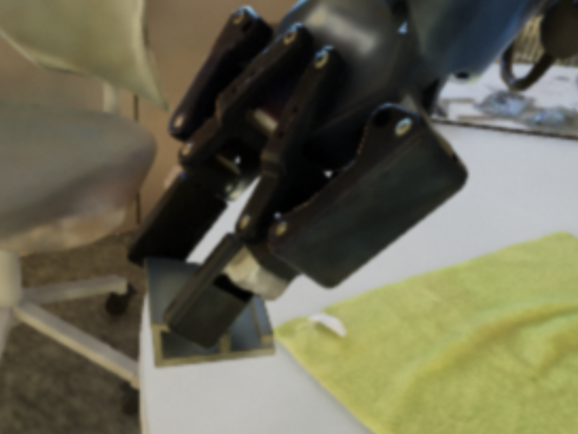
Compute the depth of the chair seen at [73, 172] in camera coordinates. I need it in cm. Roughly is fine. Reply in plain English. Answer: The camera sees the chair seen at [73, 172] at a depth of 125 cm.
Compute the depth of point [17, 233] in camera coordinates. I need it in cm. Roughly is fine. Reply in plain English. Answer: The camera sees point [17, 233] at a depth of 112 cm.
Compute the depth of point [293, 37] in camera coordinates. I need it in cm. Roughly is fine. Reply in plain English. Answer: The camera sees point [293, 37] at a depth of 26 cm.
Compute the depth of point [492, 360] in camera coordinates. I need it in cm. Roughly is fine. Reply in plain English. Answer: The camera sees point [492, 360] at a depth of 58 cm.
